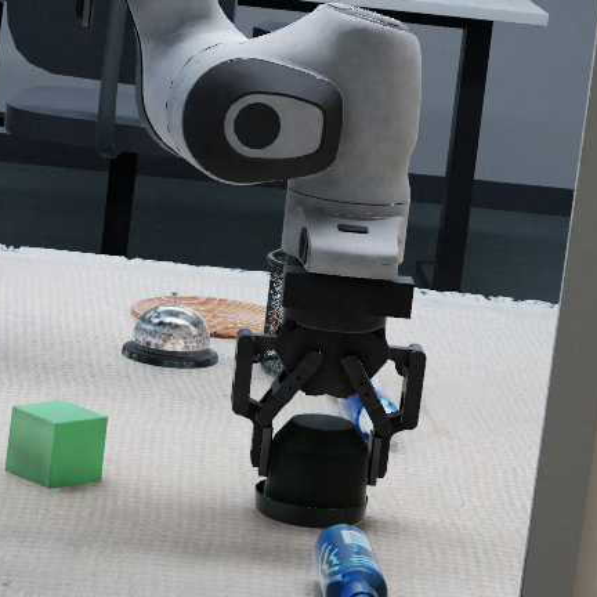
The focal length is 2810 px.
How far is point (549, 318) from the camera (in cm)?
285.6
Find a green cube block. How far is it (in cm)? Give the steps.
Location: (69, 455)
Edge pixels: (8, 438), (104, 449)
Apparent size = √((104 − 8)² + (449 − 438)²) = 97 px
True size ≈ 7.1 cm
Distance = focal length × true size ÷ apparent size = 2810 × 7.1 ÷ 97 = 205.7 cm
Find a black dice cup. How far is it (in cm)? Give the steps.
Location: (318, 460)
Edge pixels: (271, 457), (367, 464)
Apparent size = √((367 − 271)² + (464 − 457)²) = 96 px
True size ≈ 7.0 cm
Distance = focal length × true size ÷ apparent size = 2810 × 7.0 ÷ 96 = 204.9 cm
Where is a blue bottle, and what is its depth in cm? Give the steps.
Location: (354, 568)
Edge pixels: (318, 574), (375, 556)
Apparent size = √((375 − 318)² + (574 − 556)²) = 60 px
True size ≈ 3.9 cm
Distance = focal length × true size ÷ apparent size = 2810 × 3.9 ÷ 60 = 182.7 cm
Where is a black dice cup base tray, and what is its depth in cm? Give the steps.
Location: (311, 514)
Edge pixels: (254, 499), (364, 515)
Apparent size = √((364 − 254)² + (515 − 499)²) = 111 px
True size ≈ 8.1 cm
Distance = focal length × true size ÷ apparent size = 2810 × 8.1 ÷ 111 = 205.1 cm
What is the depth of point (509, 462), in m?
2.270
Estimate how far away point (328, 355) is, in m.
2.024
